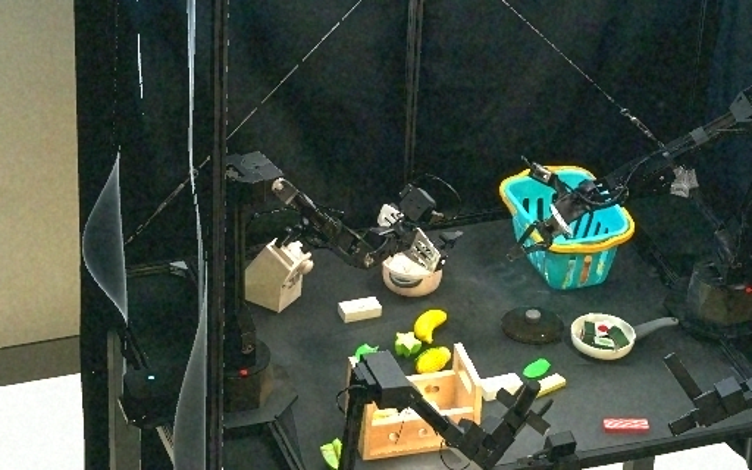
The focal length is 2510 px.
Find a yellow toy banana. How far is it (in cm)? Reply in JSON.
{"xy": [426, 323], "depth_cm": 451.0}
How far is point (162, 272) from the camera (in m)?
4.67
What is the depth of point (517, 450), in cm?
425.8
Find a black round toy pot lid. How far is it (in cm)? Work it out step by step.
Pixel: (519, 328)
Opposite edges: (501, 325), (563, 325)
Size in the image = 563 - 501 = 62 px
Real size: about 11.3 cm
Depth = focal length * real size / size in the image = 2510 * 11.3 / 62 = 457.5 cm
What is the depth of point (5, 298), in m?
5.52
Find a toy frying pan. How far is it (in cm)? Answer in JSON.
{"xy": [655, 325], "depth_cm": 453.3}
